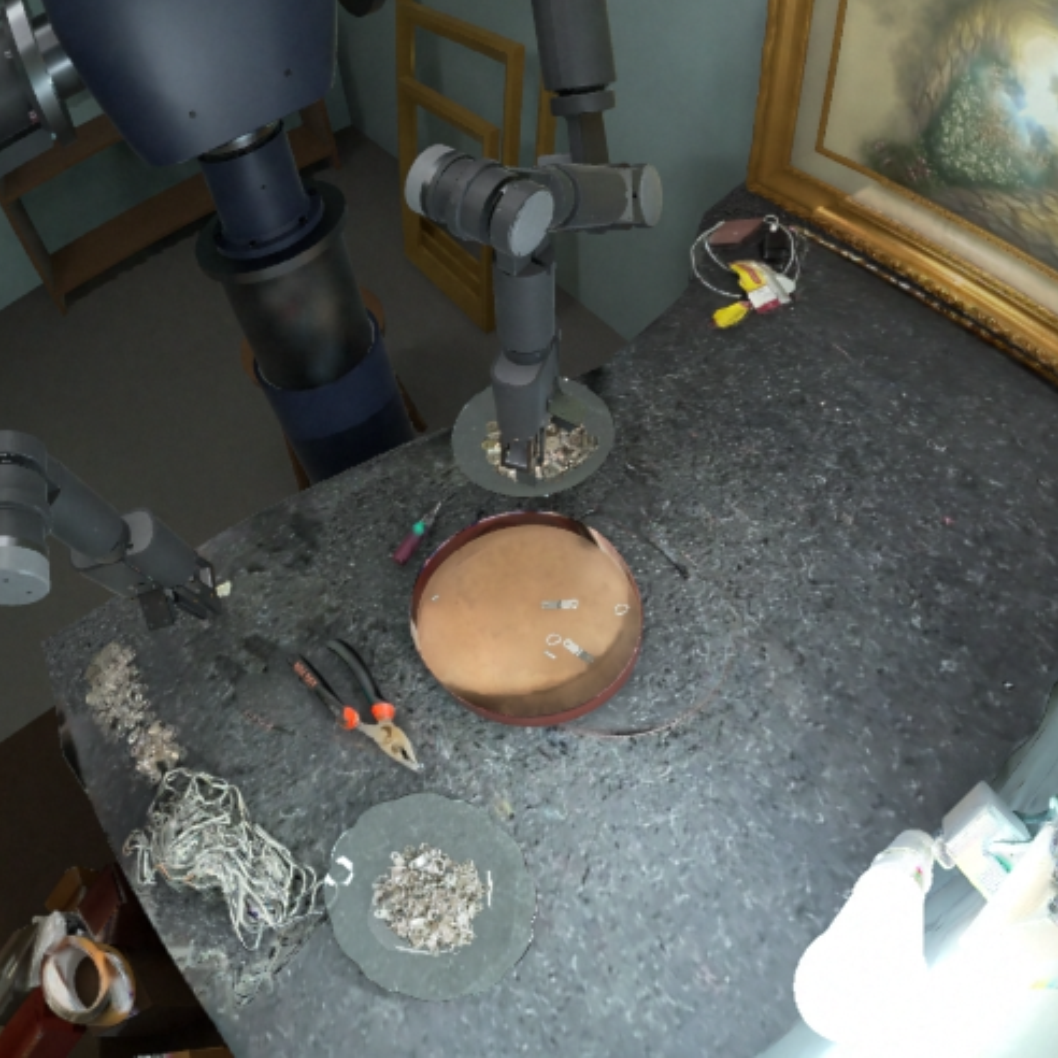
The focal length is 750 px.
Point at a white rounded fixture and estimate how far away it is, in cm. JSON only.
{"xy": [861, 964], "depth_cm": 29.4}
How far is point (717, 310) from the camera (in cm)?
99.5
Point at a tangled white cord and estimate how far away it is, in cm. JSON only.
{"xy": [239, 867], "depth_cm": 53.2}
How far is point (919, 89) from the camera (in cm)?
87.9
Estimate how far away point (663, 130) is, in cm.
145.0
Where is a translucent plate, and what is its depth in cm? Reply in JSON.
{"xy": [465, 422], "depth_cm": 86.1}
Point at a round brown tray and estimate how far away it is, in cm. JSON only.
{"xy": [472, 648], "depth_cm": 70.1}
